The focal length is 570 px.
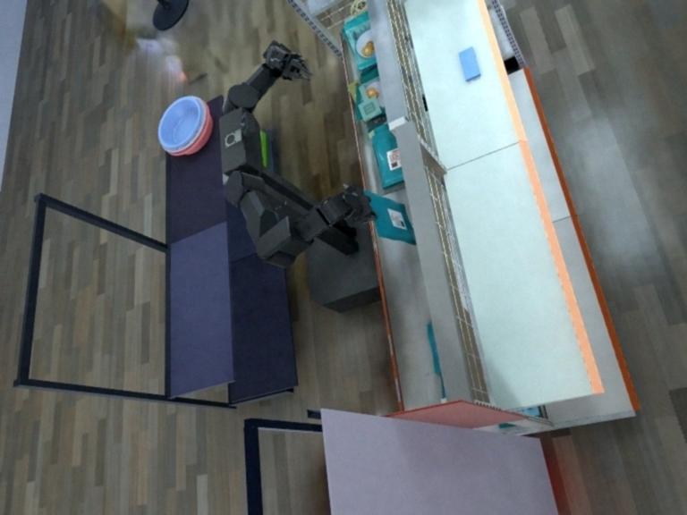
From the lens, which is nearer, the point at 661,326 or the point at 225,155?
the point at 225,155

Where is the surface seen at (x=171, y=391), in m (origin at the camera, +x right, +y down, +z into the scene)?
(-0.915, 0.711, 3.009)

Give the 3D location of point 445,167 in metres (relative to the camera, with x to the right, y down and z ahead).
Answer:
(0.383, -0.339, 2.138)

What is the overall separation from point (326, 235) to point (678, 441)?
5.794 feet

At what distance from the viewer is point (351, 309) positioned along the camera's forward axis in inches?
126.57

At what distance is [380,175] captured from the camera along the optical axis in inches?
88.69

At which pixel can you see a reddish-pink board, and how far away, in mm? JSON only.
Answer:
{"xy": [455, 410], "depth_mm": 1342}

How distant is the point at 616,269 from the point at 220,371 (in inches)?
77.78

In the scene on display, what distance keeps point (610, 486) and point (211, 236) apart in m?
2.310

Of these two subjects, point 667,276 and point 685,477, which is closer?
point 685,477

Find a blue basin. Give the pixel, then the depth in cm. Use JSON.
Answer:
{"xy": [198, 105], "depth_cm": 337.6}

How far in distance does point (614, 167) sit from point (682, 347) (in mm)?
901

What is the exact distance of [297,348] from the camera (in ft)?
11.084

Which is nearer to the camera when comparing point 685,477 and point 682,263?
point 685,477

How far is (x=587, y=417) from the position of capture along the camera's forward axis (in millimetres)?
2386

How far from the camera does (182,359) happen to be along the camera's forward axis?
119.43 inches

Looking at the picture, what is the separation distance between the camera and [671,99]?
2.711 m

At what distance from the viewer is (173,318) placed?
316.3cm

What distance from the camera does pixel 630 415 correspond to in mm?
2340

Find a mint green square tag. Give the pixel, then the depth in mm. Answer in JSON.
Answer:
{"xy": [366, 108], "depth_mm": 2346}

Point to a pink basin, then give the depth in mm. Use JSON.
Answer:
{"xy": [197, 144], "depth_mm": 3400}
